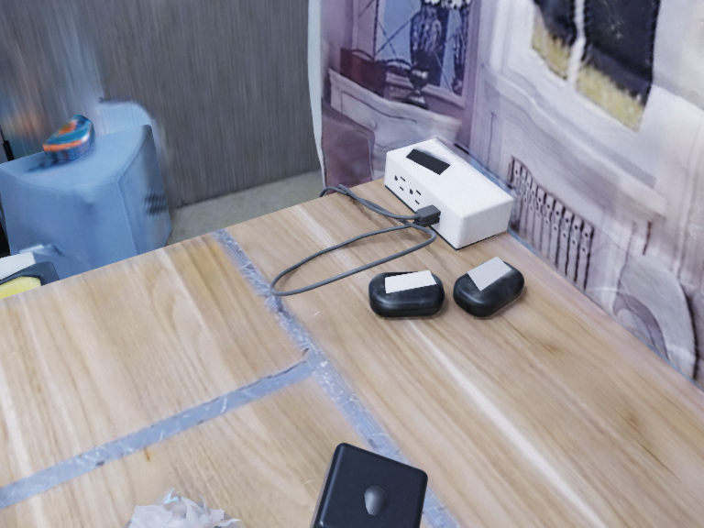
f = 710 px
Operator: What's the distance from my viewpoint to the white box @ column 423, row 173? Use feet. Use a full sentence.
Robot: The white box @ column 423, row 173 appears at a camera distance of 2.5 feet.
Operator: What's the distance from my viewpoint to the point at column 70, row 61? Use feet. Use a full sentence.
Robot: The point at column 70, row 61 appears at a camera distance of 5.8 feet.
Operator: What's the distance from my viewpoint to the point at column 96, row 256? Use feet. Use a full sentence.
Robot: The point at column 96, row 256 appears at a camera distance of 5.8 feet.
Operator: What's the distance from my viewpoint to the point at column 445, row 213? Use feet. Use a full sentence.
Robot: The point at column 445, row 213 appears at a camera distance of 2.4 feet.
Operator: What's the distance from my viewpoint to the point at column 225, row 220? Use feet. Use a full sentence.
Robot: The point at column 225, row 220 appears at a camera distance of 7.0 feet.
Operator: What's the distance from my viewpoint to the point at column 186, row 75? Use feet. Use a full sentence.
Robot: The point at column 186, row 75 appears at a camera distance of 6.4 feet.
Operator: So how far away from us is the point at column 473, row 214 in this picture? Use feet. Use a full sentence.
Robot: Seen from the camera, the point at column 473, row 214 lies at a depth of 2.4 feet.
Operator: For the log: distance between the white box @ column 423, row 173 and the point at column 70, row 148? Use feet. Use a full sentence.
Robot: The direct distance between the white box @ column 423, row 173 and the point at column 70, row 148 works out to 3.9 feet.
